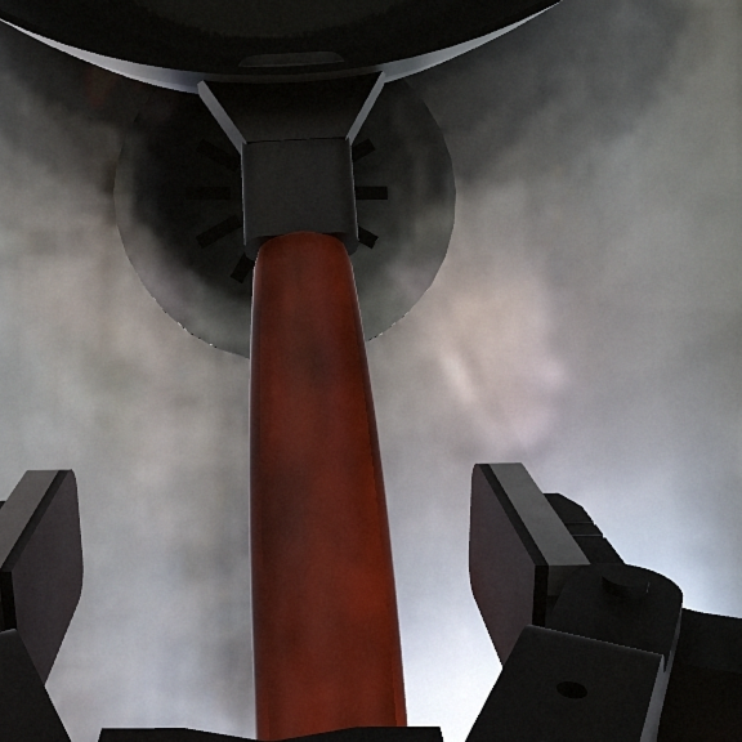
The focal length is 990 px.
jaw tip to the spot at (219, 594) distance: 13.9 centimetres.
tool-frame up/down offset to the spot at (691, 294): 0.7 centimetres up.
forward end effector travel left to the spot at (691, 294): 15.4 centimetres.
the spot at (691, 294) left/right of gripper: Right.
